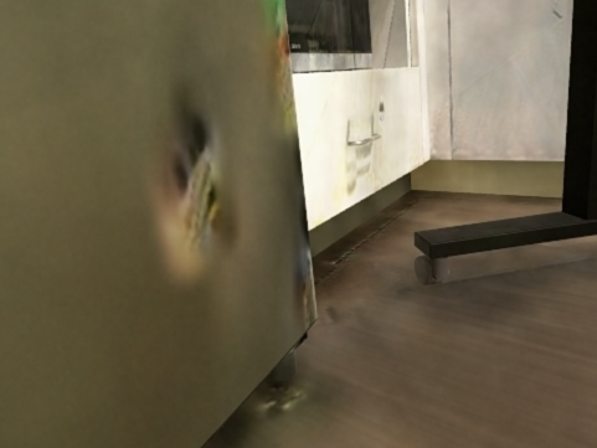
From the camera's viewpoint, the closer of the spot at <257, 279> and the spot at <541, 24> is the spot at <257, 279>.
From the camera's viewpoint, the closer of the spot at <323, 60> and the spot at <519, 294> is the spot at <519, 294>.
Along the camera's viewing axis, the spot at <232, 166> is 32.9 cm out.
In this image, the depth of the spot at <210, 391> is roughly 33.4 cm.
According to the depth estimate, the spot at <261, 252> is 37.6 cm from the camera.
